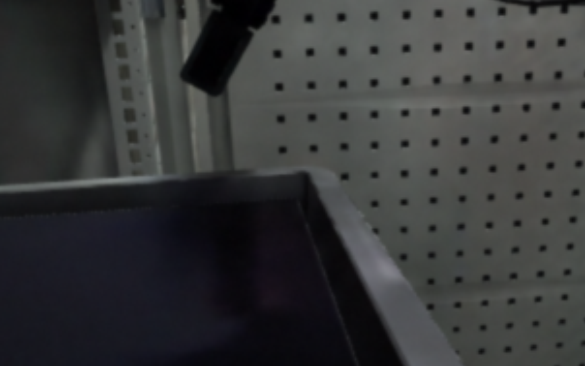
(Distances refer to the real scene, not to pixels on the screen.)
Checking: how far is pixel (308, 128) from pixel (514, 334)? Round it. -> About 41 cm
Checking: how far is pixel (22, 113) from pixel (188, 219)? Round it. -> About 51 cm
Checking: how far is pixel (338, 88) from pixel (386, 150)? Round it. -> About 10 cm
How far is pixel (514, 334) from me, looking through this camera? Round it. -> About 80 cm
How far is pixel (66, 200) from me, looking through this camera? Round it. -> About 33 cm
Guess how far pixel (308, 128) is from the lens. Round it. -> About 70 cm
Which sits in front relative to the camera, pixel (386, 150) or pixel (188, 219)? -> Pixel (188, 219)
